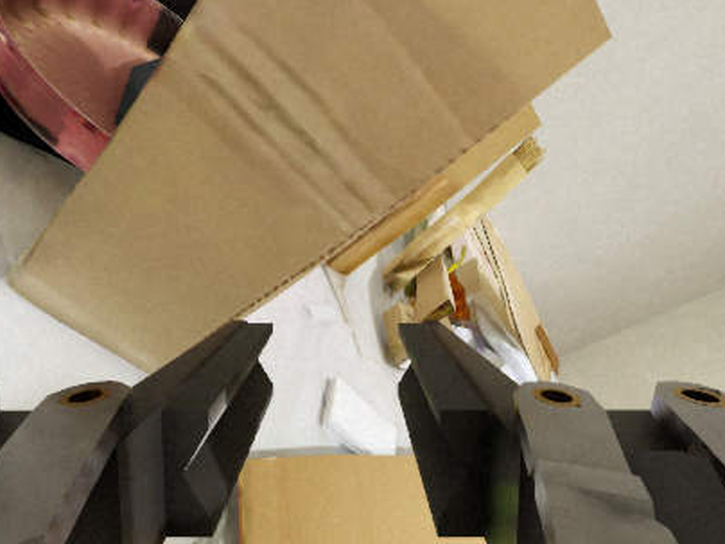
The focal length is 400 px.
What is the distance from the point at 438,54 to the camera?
132 millimetres

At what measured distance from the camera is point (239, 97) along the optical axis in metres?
0.141

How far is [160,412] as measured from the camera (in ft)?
0.204

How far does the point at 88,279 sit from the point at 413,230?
1.959 feet

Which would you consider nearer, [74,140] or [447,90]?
[447,90]

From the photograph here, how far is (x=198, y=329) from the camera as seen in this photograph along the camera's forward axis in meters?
0.226

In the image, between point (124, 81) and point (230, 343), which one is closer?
point (230, 343)

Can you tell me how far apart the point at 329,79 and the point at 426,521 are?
377mm

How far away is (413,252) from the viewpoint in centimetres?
63.5

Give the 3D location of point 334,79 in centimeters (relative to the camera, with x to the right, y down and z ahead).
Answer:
(-1.0, -6.8, 13.7)

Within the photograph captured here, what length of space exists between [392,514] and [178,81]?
350 millimetres

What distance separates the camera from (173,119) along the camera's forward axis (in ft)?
0.484

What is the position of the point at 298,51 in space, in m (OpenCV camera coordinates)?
(-0.022, -0.075, 0.131)

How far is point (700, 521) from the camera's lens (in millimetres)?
54

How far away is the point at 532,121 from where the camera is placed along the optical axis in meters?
0.409

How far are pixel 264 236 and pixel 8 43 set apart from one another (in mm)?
183

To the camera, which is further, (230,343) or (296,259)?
(296,259)
